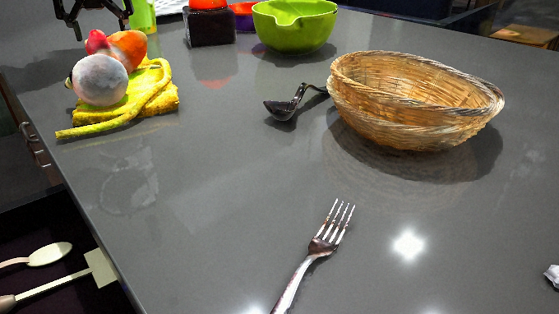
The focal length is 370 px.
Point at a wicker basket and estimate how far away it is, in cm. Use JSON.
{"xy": [414, 90], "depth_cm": 57.1}
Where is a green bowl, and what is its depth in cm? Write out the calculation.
Pixel: (302, 36)
Endpoints: (255, 27), (333, 27)
Size in the image = 333 − 255 = 78 px
Real size ≈ 16.7 cm
Distance from the camera = focal length × real size ÷ size in the image = 370 × 16.7 ÷ 78 = 79.2 cm
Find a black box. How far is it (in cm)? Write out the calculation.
Pixel: (218, 20)
Endpoints: (184, 25), (234, 20)
Size in the image = √((234 − 184)² + (25 − 20)²) = 50 px
Real size ≈ 12.1 cm
Distance from the camera = focal length × real size ÷ size in the image = 370 × 12.1 ÷ 50 = 89.5 cm
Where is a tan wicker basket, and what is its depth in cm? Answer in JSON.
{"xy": [371, 128], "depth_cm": 45.7}
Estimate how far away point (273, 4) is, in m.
0.867
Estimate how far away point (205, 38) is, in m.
0.865
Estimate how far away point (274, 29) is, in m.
0.748
